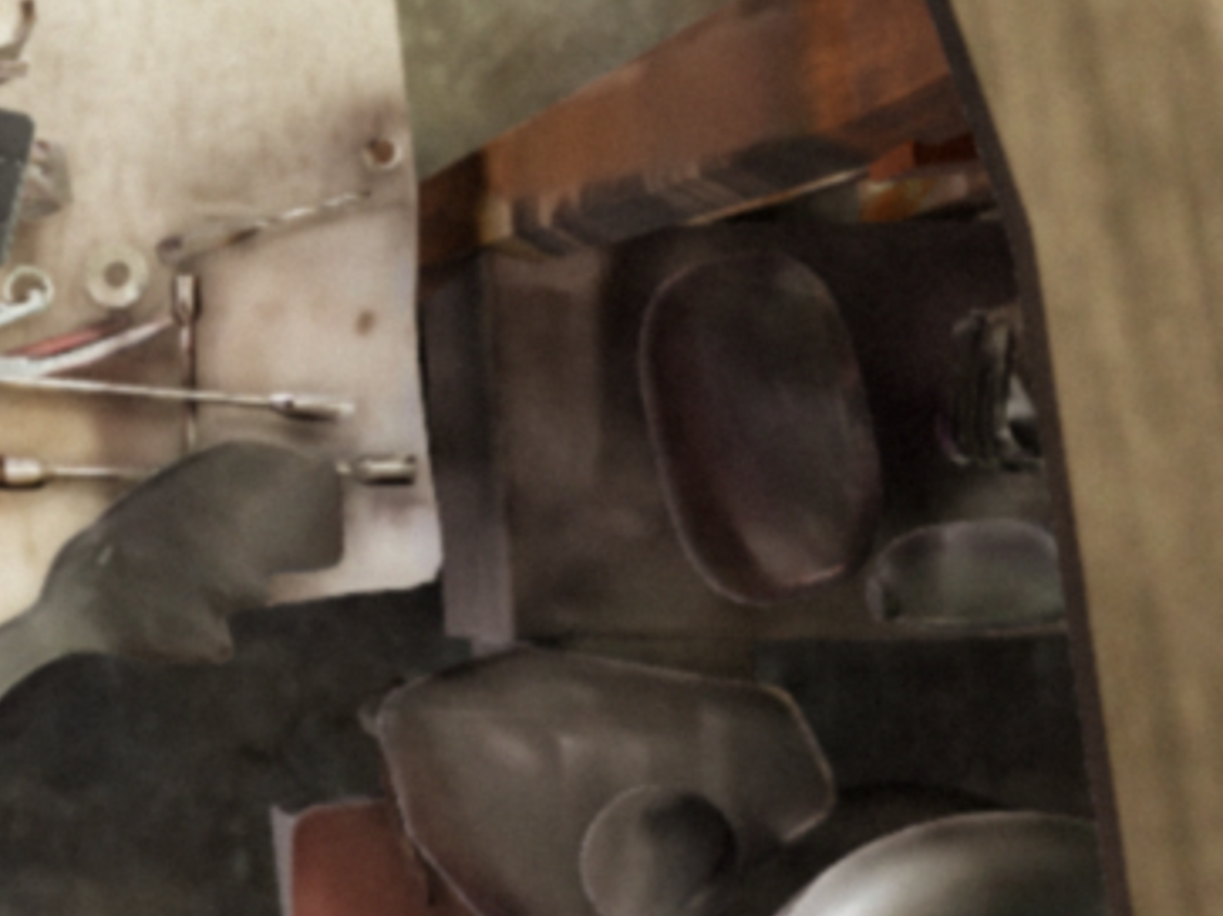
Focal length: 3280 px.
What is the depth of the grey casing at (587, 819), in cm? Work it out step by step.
Actual span ≈ 23.0 cm
Edges: (394, 787), (781, 853)
Span in pixels = √((781 − 394)² + (853 − 787)²) = 393 px
Depth = focal length × actual span / span in pixels = 3280 × 23.0 / 393 = 192.0 cm
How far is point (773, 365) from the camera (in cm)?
182.8
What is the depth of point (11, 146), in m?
1.418
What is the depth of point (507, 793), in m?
1.880
